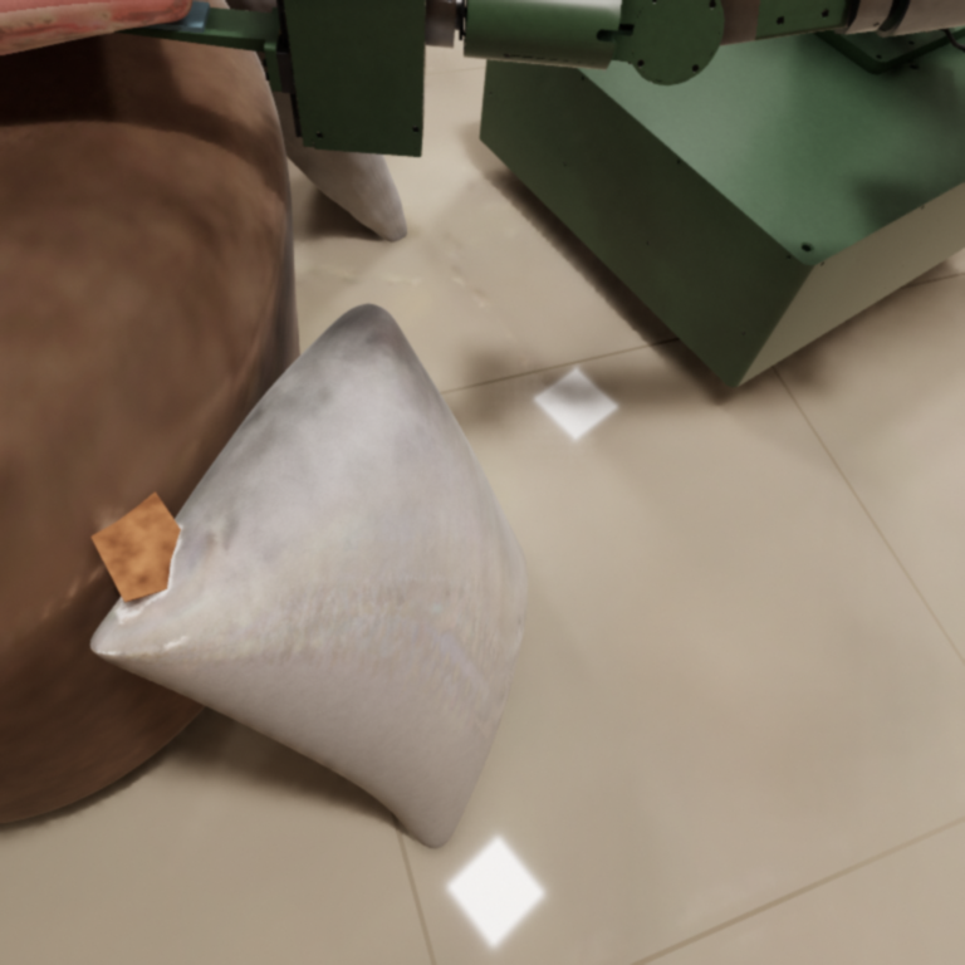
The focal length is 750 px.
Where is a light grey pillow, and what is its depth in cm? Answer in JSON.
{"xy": [354, 475], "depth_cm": 39.5}
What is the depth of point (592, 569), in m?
0.791
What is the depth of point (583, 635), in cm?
75.5
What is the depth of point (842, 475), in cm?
87.9
